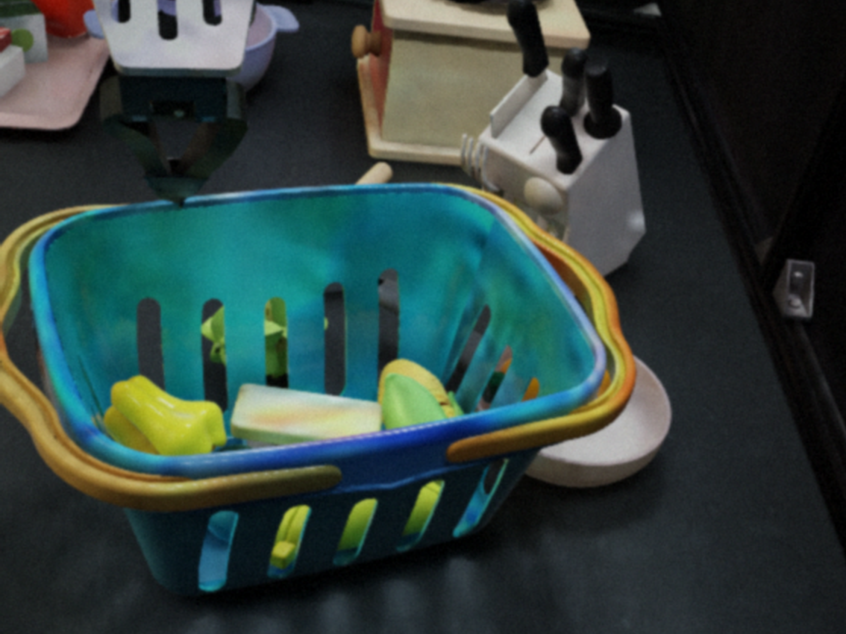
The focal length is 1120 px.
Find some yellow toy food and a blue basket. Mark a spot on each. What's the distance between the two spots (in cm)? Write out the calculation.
Yellow toy food: pixel (170, 419), depth ≈ 53.2 cm
Blue basket: pixel (82, 352), depth ≈ 53.5 cm
Gap in the image plane ≈ 5.3 cm
Depth gap = 53.5 − 53.2 = 0.3 cm
Total distance = √(gap in the image plane² + depth gap²) = √(5.3² + 0.3²) = 5.3 cm
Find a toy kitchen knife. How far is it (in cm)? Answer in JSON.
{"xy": [569, 88], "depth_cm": 65.2}
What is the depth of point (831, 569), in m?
0.625
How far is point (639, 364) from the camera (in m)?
0.673
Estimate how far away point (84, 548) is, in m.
0.544
